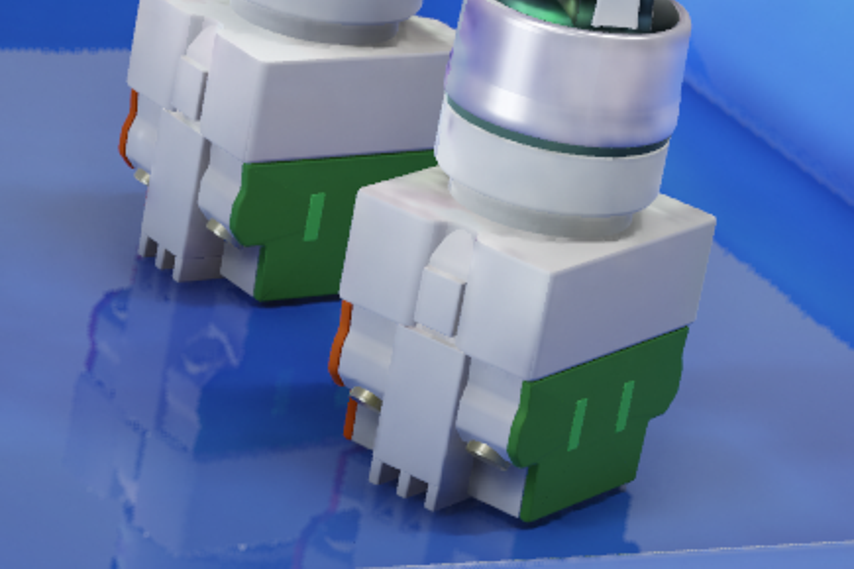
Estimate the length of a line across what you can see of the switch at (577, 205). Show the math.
True size ≈ 3.7 cm
Edge pixels: (418, 171), (714, 234)
Apparent size = sqrt((714 - 418)^2 + (234 - 171)^2) = 303 px
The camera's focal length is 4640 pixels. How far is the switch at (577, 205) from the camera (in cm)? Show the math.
Depth = focal length * true size / apparent size = 4640 * 3.7 / 303 = 56.7 cm
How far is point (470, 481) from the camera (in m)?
0.564
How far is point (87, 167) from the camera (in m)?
0.652
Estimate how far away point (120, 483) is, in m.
0.552
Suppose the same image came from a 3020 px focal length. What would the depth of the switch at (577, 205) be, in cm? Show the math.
Depth = focal length * true size / apparent size = 3020 * 3.7 / 303 = 36.9 cm
